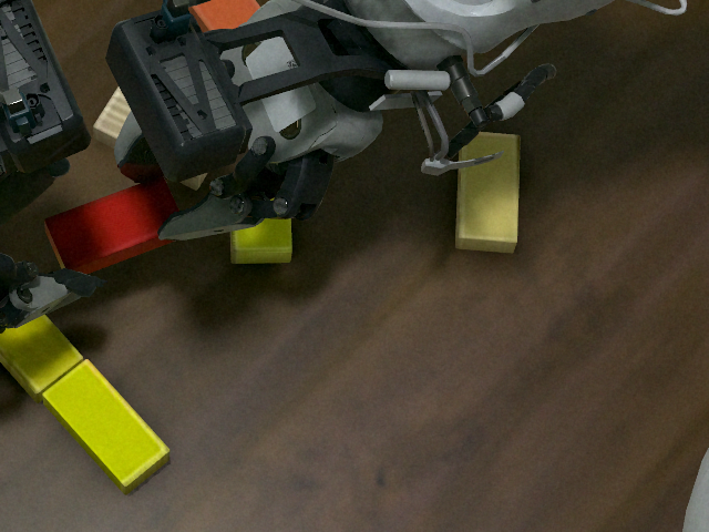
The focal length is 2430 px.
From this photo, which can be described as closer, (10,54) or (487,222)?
(10,54)

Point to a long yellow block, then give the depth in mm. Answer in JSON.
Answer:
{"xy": [84, 399], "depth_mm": 1152}

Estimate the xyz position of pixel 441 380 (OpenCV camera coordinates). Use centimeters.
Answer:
(4.3, 5.6, 118.7)

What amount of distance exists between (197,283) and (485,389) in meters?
0.15

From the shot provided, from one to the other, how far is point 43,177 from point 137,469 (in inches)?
5.66

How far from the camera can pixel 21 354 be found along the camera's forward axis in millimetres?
1158

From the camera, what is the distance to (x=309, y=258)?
1.21m

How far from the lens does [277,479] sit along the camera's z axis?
1.16m

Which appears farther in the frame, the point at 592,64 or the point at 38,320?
the point at 592,64

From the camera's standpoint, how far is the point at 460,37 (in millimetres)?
1031

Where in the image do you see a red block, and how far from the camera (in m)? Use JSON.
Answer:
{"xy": [86, 235], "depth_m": 1.135}

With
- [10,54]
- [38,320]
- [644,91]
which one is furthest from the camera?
[644,91]

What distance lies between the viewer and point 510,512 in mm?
1163

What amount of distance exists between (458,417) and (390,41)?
0.738ft

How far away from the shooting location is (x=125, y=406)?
3.781ft

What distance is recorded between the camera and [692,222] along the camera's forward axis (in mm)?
1232

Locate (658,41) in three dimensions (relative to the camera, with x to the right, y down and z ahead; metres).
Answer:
(0.159, -0.117, 1.271)

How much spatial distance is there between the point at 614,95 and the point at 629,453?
7.67 inches

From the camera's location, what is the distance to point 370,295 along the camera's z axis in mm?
1201
